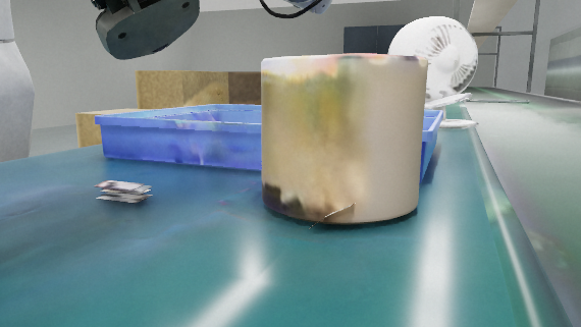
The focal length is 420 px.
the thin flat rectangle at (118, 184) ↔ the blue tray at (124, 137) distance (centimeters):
15.7
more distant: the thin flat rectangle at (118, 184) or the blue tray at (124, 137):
blue tray
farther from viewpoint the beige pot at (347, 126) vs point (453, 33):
point (453, 33)
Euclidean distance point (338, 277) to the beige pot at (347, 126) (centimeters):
8.3
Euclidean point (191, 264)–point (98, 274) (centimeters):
3.9
